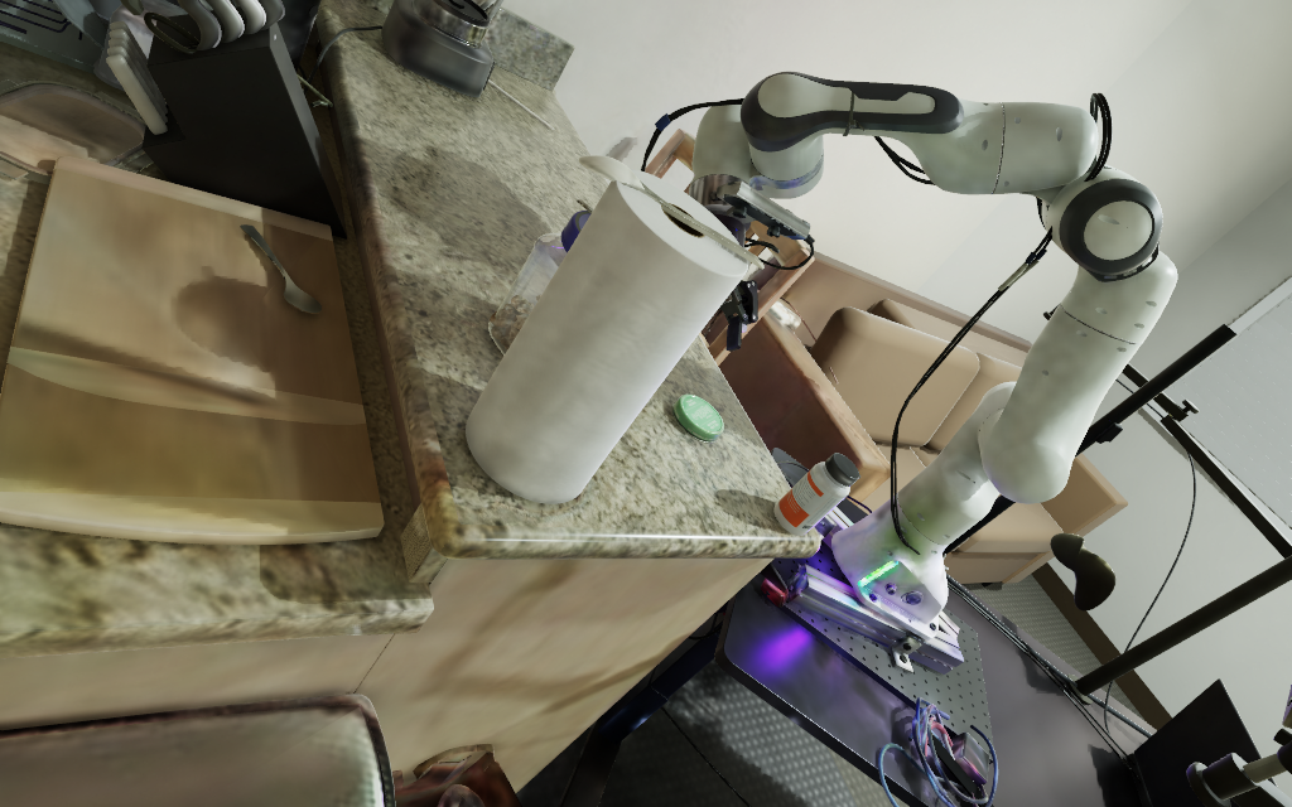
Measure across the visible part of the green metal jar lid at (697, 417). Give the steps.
Physical size ≈ 7.0 cm
Edge pixels: (678, 399), (718, 438)
Size in the image = √((718 - 678)² + (438 - 399)²) = 56 px
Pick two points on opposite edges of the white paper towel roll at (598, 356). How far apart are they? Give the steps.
Physical size ≈ 12.6 cm
Edge pixels: (530, 312), (654, 392)
Size in the image = √((654 - 530)² + (392 - 312)²) = 148 px
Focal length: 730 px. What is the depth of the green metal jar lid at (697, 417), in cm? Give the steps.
Depth = focal length × physical size / size in the image = 730 × 7.0 / 56 = 91.2 cm
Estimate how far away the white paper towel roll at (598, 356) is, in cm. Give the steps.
Depth = focal length × physical size / size in the image = 730 × 12.6 / 148 = 62.1 cm
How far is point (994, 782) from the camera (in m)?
1.08
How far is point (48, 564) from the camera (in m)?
0.53
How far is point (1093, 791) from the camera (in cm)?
126.9
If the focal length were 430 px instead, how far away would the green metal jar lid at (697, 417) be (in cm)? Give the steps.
Depth = focal length × physical size / size in the image = 430 × 7.0 / 56 = 53.8 cm
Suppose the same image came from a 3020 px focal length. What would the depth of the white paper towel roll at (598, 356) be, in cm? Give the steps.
Depth = focal length × physical size / size in the image = 3020 × 12.6 / 148 = 257.1 cm
